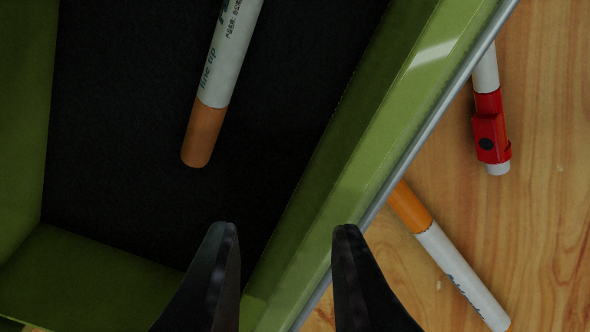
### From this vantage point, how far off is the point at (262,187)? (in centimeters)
I'd say 21.5 cm.

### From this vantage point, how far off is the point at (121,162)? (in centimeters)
I'd say 21.7 cm.

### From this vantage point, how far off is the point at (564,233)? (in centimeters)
I'd say 23.8 cm.

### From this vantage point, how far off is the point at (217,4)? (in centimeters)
I'd say 17.1 cm.

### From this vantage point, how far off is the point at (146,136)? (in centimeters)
I'd say 20.7 cm.

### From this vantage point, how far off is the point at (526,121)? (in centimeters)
I'd say 20.7 cm.

